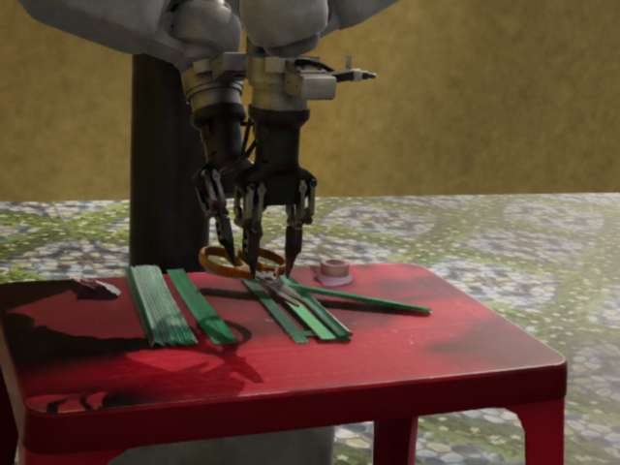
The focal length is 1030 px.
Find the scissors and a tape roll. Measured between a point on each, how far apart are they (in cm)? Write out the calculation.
Scissors: at (278, 284), depth: about 117.9 cm
Tape roll: at (326, 268), depth: about 145.4 cm
Difference in the image plane: about 6.1 cm
Depth difference = 145.4 - 117.9 = 27.5 cm
Distance = sqrt(difference in the image plane^2 + depth difference^2) = sqrt(6.1^2 + 27.5^2) = 28.2 cm
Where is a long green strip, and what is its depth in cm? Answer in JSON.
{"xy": [178, 280], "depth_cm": 140.3}
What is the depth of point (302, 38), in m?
1.084
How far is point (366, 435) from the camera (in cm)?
212.9
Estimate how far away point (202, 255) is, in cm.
124.5
